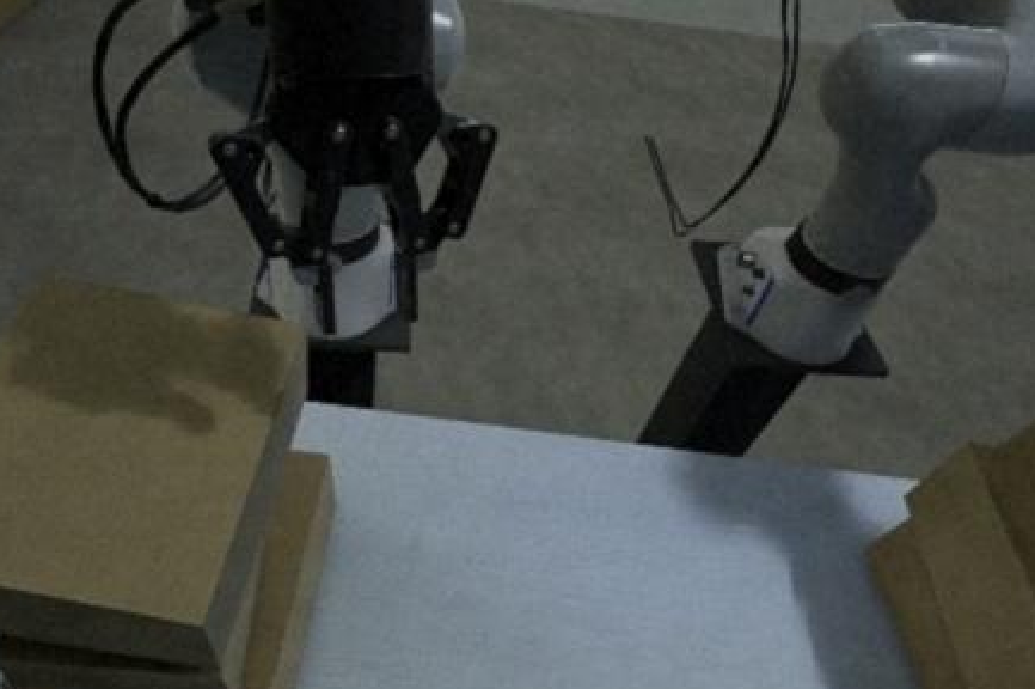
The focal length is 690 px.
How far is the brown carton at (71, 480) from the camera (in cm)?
45.0
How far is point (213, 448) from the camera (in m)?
0.428
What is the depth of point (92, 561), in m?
0.373
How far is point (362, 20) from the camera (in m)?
0.278
